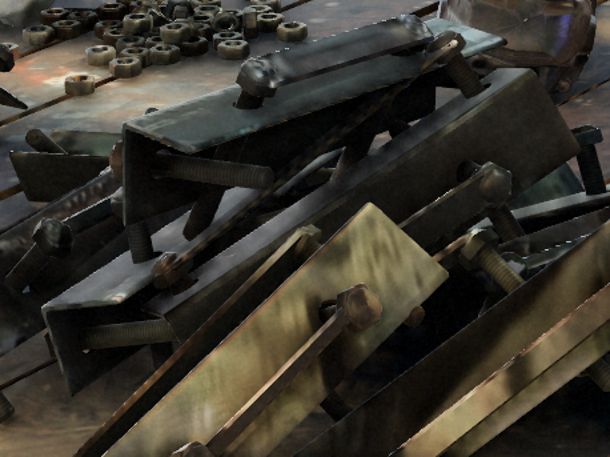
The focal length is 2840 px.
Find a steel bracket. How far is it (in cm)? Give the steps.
Position in the image: (528, 131)
Edge pixels: (170, 327), (536, 73)
Apparent span = √((536 - 170)² + (327 - 73)²) = 446 px
Real span ≈ 14.8 cm
Distance from the camera = focal length × real span / apparent span = 2840 × 14.8 / 446 = 94.2 cm
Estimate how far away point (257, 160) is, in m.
0.932
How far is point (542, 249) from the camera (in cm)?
92.4
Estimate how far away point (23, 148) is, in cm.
118.7
